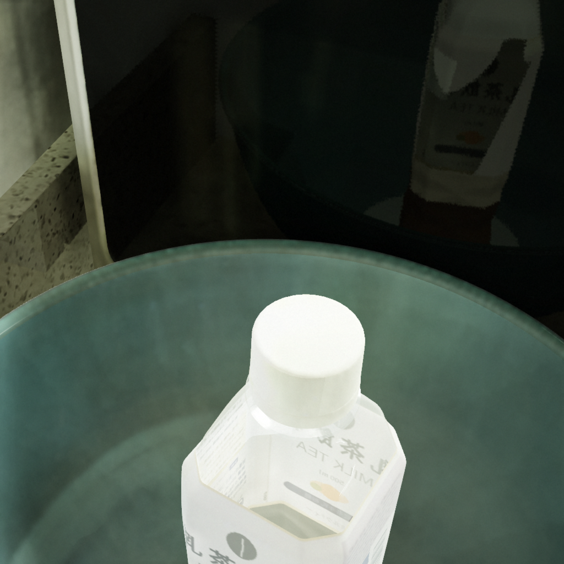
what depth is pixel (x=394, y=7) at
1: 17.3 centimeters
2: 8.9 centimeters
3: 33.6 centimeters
3: 33.6 centimeters
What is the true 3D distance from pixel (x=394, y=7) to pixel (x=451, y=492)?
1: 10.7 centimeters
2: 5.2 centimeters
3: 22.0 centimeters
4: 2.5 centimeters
3: 22.0 centimeters
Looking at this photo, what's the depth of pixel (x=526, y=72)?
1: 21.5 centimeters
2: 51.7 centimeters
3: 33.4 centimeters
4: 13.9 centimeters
3: 33.4 centimeters
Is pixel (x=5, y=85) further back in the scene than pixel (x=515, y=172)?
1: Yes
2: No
1: Yes
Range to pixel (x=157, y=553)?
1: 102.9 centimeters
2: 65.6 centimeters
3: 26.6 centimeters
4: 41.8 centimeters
4: 41.8 centimeters
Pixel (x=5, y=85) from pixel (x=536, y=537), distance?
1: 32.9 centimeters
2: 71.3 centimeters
1: 32.9 centimeters
